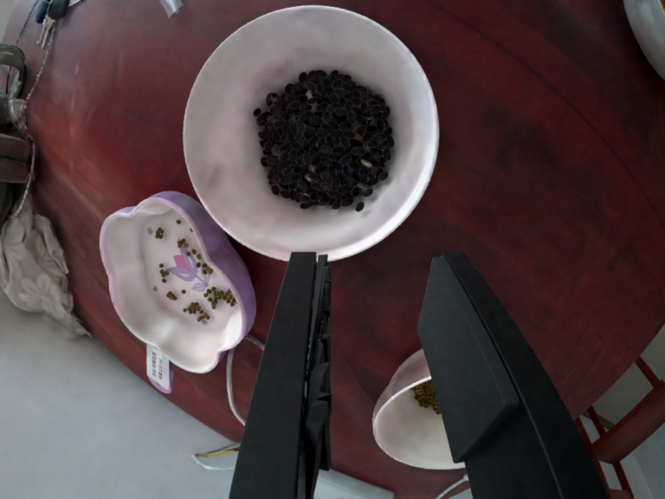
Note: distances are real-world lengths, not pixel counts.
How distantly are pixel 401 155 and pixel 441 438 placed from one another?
22.0 cm

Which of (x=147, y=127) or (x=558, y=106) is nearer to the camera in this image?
(x=558, y=106)

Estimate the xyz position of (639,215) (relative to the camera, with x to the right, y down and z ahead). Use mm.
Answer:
(236, -26, 134)

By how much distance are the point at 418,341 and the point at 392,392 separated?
60mm

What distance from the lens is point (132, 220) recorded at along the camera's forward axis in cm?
20.6

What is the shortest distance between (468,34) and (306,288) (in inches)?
6.95

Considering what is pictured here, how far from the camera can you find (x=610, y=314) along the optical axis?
0.164m

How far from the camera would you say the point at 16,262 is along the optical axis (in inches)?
8.59

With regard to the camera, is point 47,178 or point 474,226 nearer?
point 474,226

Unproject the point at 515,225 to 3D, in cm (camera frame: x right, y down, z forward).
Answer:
(11.9, -1.5, 16.3)

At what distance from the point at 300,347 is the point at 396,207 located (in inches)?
4.00

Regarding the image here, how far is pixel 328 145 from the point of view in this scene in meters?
0.153

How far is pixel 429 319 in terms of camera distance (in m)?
0.075

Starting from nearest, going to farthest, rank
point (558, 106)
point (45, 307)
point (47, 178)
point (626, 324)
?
point (558, 106)
point (626, 324)
point (47, 178)
point (45, 307)

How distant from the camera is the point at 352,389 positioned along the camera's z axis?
23.6 centimetres

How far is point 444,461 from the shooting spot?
0.590ft

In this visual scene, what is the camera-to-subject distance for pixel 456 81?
0.142 meters

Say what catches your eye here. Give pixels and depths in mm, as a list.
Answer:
- beige floral cloth (24, 279): 228 mm
- white bowl (293, 70): 144 mm
